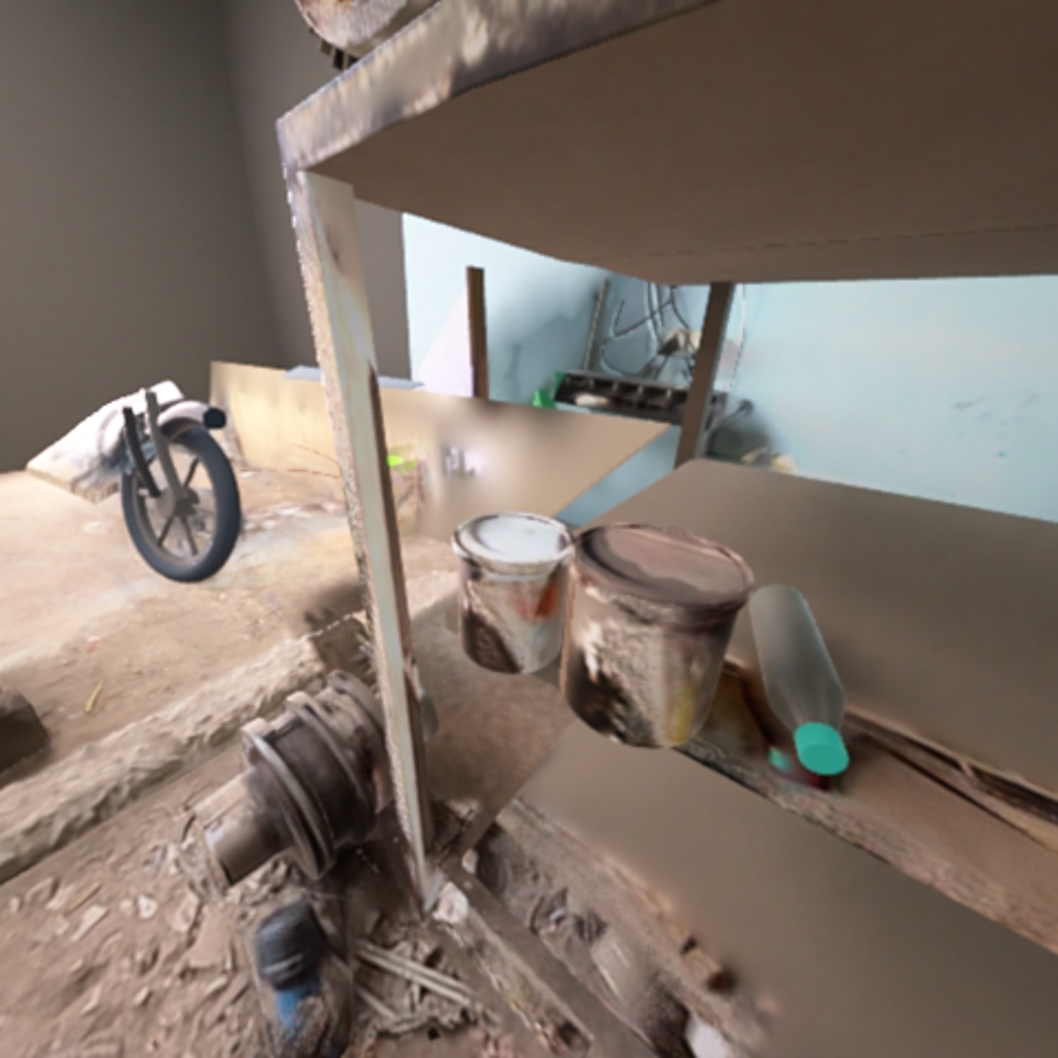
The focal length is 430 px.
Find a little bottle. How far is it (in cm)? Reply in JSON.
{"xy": [790, 631], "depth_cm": 29.5}
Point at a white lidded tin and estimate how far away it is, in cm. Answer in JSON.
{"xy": [523, 571], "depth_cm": 26.8}
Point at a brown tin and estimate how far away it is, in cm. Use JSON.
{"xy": [662, 688], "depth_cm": 23.4}
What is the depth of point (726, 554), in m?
0.268
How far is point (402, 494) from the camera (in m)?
1.801
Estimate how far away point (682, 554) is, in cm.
27.0
